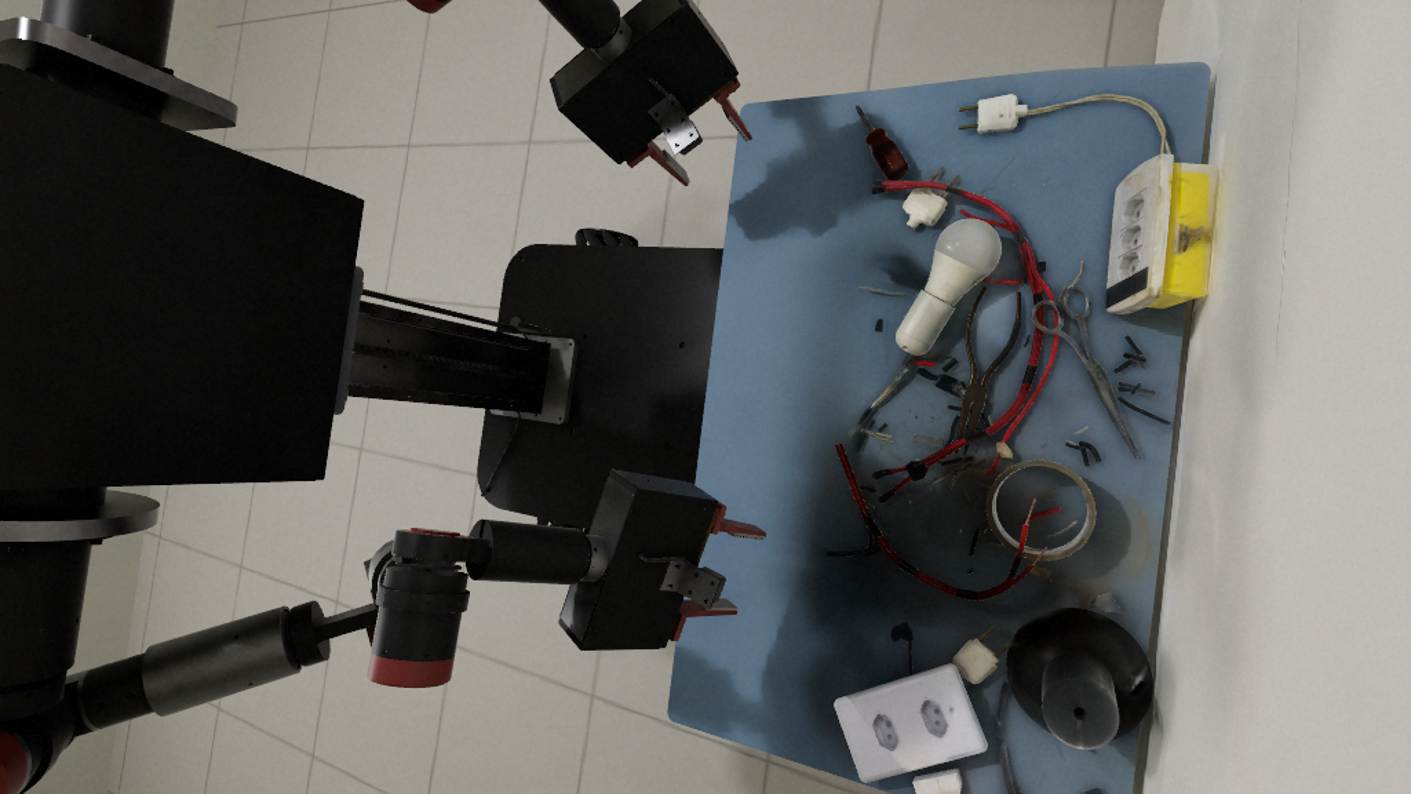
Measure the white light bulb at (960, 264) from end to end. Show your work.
Real span ~ 8.0 cm
Edge pixels: (942, 301), (983, 220)
Apparent span = sqrt((983 - 942)**2 + (301 - 220)**2) = 91 px
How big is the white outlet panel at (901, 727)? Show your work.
Real span ~ 12.4 cm
Edge pixels: (847, 744), (972, 705)
Apparent span = sqrt((972 - 847)**2 + (744 - 705)**2) = 131 px
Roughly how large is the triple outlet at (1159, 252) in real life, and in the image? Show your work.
Real span ~ 12.3 cm
Edge pixels: (1155, 307), (1168, 154)
Apparent span = sqrt((1168 - 1155)**2 + (307 - 154)**2) = 154 px
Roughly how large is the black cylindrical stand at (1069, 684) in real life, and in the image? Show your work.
Real span ~ 11.2 cm
Edge pixels: (1034, 720), (1124, 630)
Apparent span = sqrt((1124 - 1034)**2 + (720 - 630)**2) = 127 px
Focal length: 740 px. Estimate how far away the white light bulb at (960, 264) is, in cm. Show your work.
Depth = focal length * real span / apparent span = 740 * 8.0 / 91 = 65.1 cm
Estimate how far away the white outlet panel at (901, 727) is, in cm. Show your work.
Depth = focal length * real span / apparent span = 740 * 12.4 / 131 = 70.0 cm
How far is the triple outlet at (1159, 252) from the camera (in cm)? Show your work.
Depth = focal length * real span / apparent span = 740 * 12.3 / 154 = 59.1 cm
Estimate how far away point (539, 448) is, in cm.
148.8
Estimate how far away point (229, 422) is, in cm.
66.2
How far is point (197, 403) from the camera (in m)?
0.64
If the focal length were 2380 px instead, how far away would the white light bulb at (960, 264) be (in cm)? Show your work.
Depth = focal length * real span / apparent span = 2380 * 8.0 / 91 = 209.2 cm
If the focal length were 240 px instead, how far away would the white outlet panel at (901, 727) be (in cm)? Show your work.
Depth = focal length * real span / apparent span = 240 * 12.4 / 131 = 22.7 cm
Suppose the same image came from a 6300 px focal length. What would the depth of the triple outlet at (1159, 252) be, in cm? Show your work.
Depth = focal length * real span / apparent span = 6300 * 12.3 / 154 = 503.2 cm
